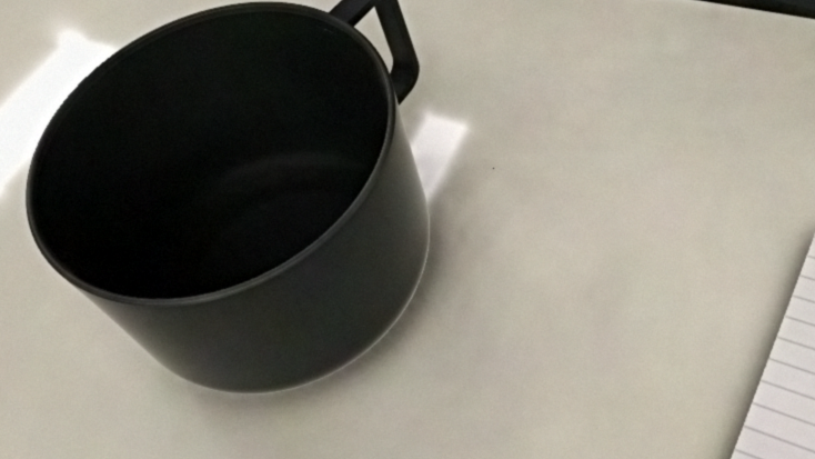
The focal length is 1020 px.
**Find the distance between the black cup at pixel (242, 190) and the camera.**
About 0.430 meters from the camera.

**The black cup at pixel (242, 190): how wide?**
Approximately 0.126 meters.

